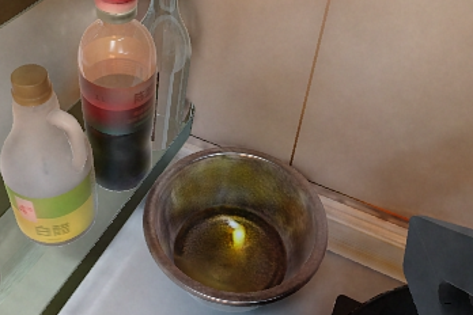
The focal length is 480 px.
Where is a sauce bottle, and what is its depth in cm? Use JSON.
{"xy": [112, 56], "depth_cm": 41.2}
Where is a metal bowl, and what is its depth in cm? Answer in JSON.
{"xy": [201, 239], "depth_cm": 59.6}
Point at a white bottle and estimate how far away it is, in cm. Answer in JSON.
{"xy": [38, 155], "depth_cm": 41.4}
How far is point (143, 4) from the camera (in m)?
0.550
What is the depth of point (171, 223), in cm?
59.3
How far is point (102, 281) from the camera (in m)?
0.570
